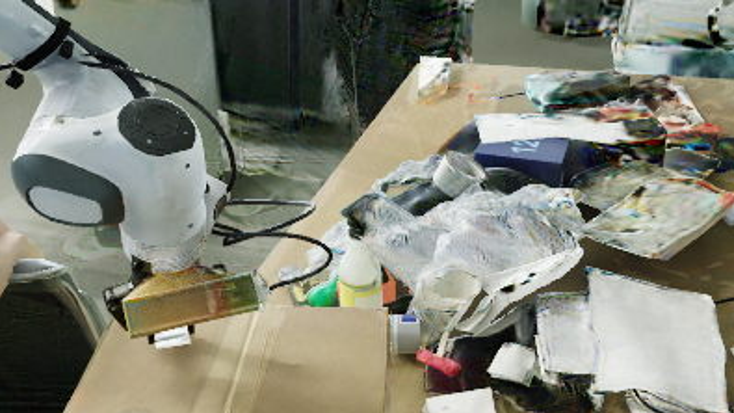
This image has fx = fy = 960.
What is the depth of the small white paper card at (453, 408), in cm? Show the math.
True size ≈ 10.1 cm
Edges: (424, 408), (494, 408)
Apparent size = 494 − 424 = 70 px
Distance from the camera = focal length × true size ÷ apparent size = 960 × 10.1 ÷ 70 = 138.5 cm
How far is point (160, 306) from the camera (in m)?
0.956
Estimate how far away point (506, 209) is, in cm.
165.5
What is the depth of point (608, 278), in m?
1.580
